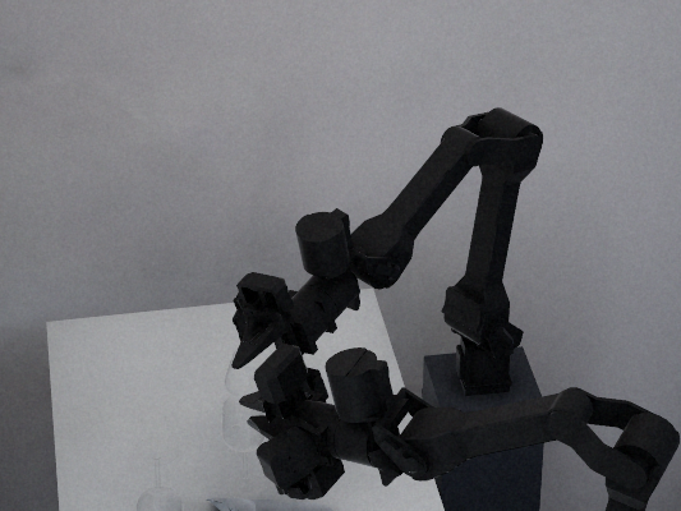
<question>When you look at this picture and think about how far things are from the camera, which would you say is nearer, the clear wine glass @ 244,433 or the spot at 122,239?</question>
<answer>the clear wine glass @ 244,433</answer>
<question>When you look at this picture and think about how far things are from the camera, which would you say is nearer, the spot at 93,491 or the spot at 65,216?</question>
<answer>the spot at 93,491</answer>
<question>When you look at this picture and think about how far things are from the camera, which would you say is nearer, the spot at 502,387 or the spot at 38,501?</question>
<answer>the spot at 502,387</answer>
<question>Camera-to-spot at 409,72 range (m)?</question>
<answer>about 3.12 meters</answer>
<question>Depth estimate for the spot at 203,331, please. I need it in m.</question>
<answer>about 3.02 meters</answer>
